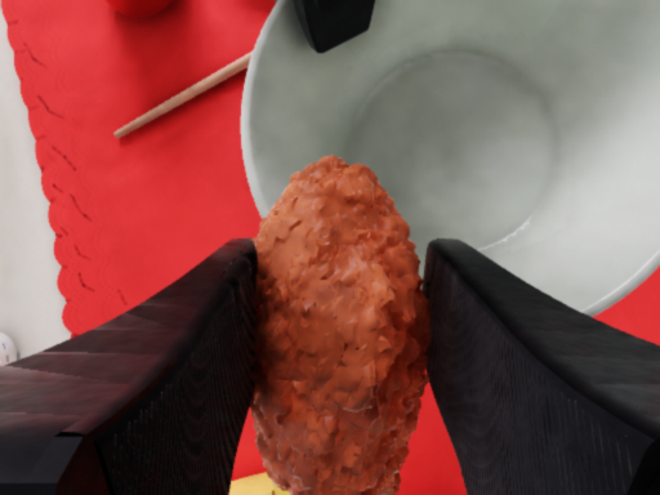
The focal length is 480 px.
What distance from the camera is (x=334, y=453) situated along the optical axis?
88mm

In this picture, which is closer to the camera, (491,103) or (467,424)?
(467,424)

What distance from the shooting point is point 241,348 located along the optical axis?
0.082 meters

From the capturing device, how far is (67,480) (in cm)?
3.0

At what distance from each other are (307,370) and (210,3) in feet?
1.039

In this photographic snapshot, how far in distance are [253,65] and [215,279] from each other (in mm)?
87

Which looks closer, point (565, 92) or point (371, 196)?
point (371, 196)

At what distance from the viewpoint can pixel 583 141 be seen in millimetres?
163

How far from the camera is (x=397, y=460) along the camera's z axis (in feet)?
0.306

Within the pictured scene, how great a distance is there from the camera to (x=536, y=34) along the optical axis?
163 millimetres

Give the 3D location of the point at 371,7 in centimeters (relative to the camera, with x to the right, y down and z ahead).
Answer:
(1.3, -7.5, 15.0)

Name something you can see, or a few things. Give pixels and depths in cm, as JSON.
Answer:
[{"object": "brown chopstick", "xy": [214, 80], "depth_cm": 31.5}]

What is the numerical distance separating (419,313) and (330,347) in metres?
0.020

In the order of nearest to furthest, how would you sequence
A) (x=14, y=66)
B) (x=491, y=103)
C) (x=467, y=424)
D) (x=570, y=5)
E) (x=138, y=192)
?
(x=467, y=424) < (x=570, y=5) < (x=491, y=103) < (x=138, y=192) < (x=14, y=66)

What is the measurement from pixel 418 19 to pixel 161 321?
15.1 centimetres

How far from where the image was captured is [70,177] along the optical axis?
0.334m

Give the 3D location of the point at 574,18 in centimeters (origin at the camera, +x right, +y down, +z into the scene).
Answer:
(7.7, -7.2, 15.2)

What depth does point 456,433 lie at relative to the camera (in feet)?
0.266
